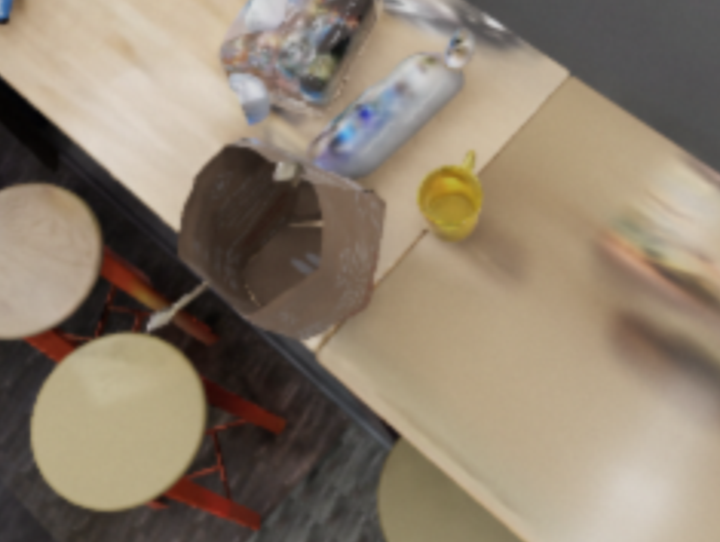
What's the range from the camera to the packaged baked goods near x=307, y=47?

1.25 metres

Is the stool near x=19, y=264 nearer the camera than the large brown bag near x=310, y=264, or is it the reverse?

the large brown bag

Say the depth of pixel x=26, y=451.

2.20 metres

